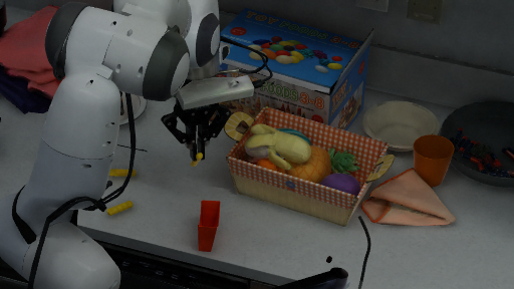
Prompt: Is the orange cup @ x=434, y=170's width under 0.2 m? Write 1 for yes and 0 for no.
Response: 1

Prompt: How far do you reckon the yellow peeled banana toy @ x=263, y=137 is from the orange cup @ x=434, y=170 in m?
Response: 0.34 m.

